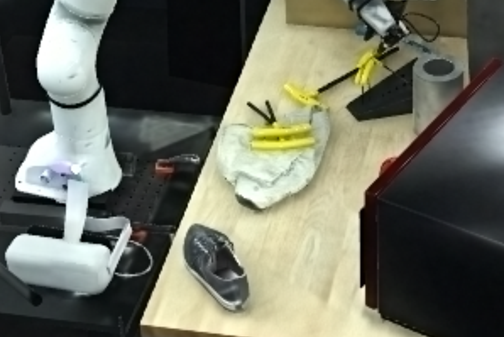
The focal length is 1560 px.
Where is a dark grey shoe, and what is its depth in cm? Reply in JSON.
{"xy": [202, 243], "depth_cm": 288.5}
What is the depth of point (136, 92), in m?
4.929
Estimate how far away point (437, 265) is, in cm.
260.0
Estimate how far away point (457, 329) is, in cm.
265.6
